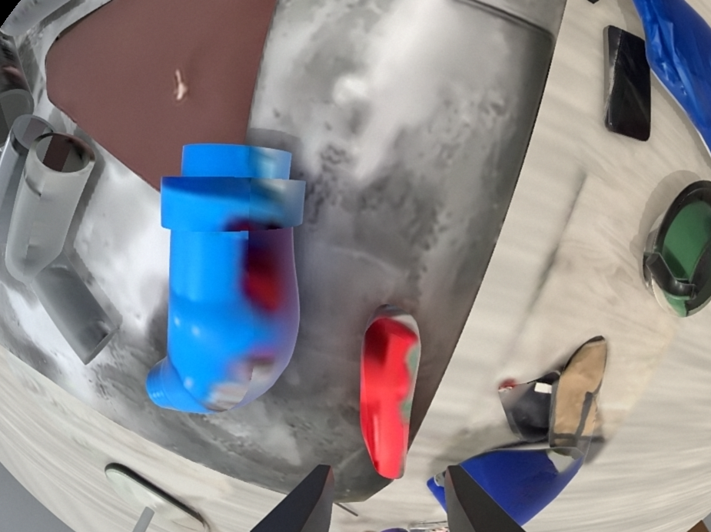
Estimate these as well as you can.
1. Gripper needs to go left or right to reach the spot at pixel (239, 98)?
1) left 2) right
1
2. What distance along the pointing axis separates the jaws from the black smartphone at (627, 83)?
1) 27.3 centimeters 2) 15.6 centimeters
1
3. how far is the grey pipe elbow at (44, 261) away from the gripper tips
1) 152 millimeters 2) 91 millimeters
1
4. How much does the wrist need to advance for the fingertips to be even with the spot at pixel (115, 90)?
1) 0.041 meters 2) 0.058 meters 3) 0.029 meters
3
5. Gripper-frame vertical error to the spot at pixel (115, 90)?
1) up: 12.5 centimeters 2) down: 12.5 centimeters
1
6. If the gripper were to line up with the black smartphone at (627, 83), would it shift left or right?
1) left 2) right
2
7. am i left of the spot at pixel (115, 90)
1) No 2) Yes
1
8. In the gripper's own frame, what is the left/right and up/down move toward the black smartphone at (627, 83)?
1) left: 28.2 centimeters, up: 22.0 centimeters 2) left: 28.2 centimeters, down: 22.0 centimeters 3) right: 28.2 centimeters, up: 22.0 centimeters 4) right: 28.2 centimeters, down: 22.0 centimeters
3
